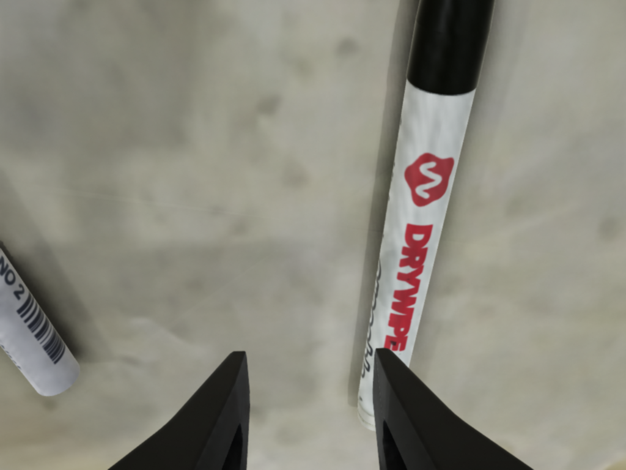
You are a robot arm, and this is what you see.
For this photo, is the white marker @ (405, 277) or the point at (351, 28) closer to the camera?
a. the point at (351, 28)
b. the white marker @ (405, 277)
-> a. the point at (351, 28)
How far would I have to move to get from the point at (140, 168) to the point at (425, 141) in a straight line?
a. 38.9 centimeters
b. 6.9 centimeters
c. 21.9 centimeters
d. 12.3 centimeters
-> b. 6.9 centimeters
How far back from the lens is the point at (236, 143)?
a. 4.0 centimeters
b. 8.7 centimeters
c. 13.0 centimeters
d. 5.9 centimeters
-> c. 13.0 centimeters
